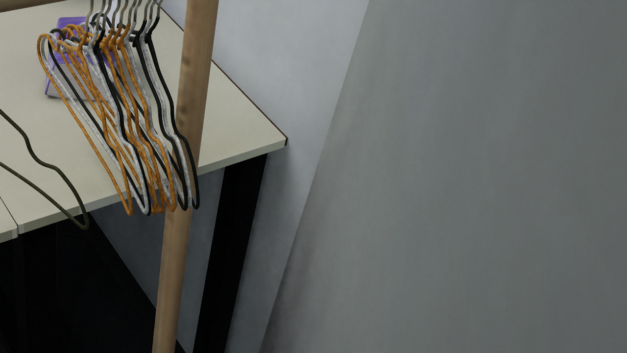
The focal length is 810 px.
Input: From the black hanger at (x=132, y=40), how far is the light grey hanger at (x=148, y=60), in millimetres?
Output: 29
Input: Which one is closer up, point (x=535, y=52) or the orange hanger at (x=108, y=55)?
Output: point (x=535, y=52)
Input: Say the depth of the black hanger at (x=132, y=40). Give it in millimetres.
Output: 838
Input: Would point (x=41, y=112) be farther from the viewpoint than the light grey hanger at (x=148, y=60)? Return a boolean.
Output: True
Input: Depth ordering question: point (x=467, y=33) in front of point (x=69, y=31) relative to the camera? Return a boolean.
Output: True
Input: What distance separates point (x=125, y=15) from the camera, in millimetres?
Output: 1306
